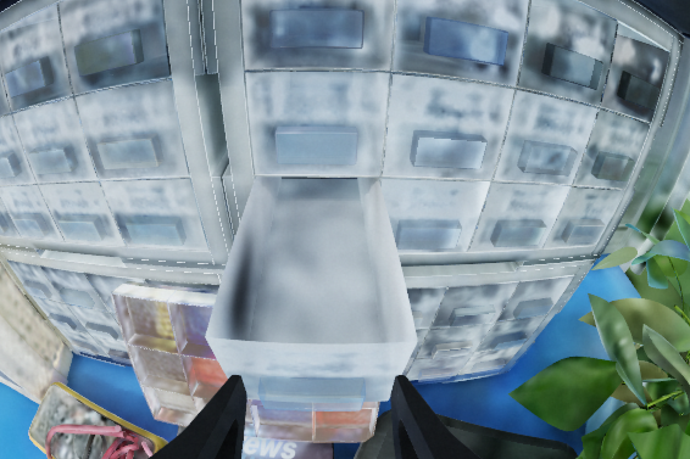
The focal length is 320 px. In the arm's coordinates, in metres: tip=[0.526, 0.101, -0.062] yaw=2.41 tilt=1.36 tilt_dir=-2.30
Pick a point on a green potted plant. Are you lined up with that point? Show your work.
Green potted plant: pixel (647, 364)
Going straight down, the gripper lands at: (318, 399)
Gap right in the image: about 0.301 m
Gap up in the image: about 0.001 m
Image right, in the arm's axes = (cos(yaw), sin(yaw)) = (cos(2.41), sin(2.41)) = (-0.744, 0.668)
Image up, in the arm's axes = (-sin(yaw), cos(yaw)) = (-0.668, -0.744)
Move = gap right * image right + gap up * image up = 0.301 * (-0.744, 0.668) + 0.001 * (-0.668, -0.744) = (-0.225, 0.200) m
Target = tip + move = (0.526, 0.101) + (-0.225, 0.200) = (0.301, 0.301) m
Distance to move = sqrt((-0.225)^2 + 0.200^2) = 0.301 m
Lined up (within 0.02 m)? 0.301 >= 0.02, so no
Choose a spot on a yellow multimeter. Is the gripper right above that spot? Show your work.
Yellow multimeter: pixel (113, 446)
Going straight down, the gripper lands at: (318, 399)
Gap right in the image: about -0.182 m
Gap up in the image: about -0.019 m
Image right, in the arm's axes = (cos(yaw), sin(yaw)) = (cos(2.41), sin(2.41)) = (-0.744, 0.668)
Image up, in the arm's axes = (-sin(yaw), cos(yaw)) = (-0.668, -0.744)
Move = gap right * image right + gap up * image up = -0.182 * (-0.744, 0.668) + (-0.019) * (-0.668, -0.744) = (0.148, -0.107) m
Target = tip + move = (0.526, 0.101) + (0.148, -0.107) = (0.674, -0.006) m
Distance to move = sqrt(0.148^2 + (-0.107)^2) = 0.183 m
Lined up (within 0.02 m)? 0.183 >= 0.02, so no
